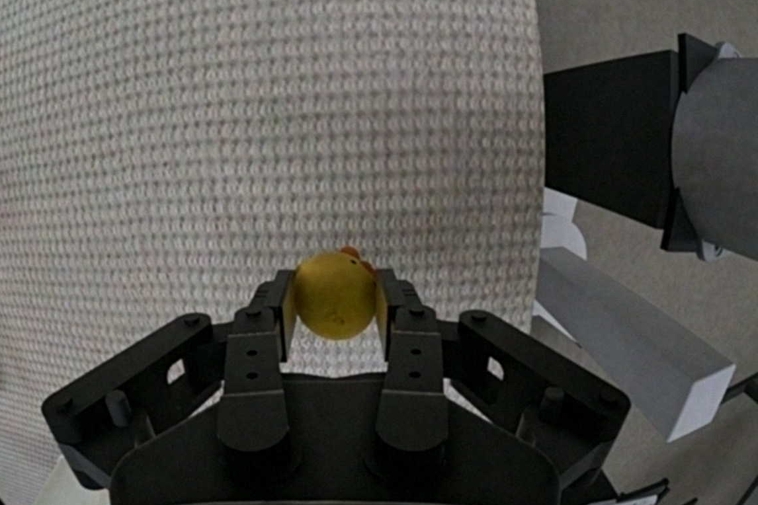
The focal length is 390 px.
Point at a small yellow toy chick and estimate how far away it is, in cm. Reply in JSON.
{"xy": [335, 280], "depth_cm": 14.2}
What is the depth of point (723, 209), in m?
0.17
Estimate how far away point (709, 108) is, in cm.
17.0
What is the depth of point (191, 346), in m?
0.10
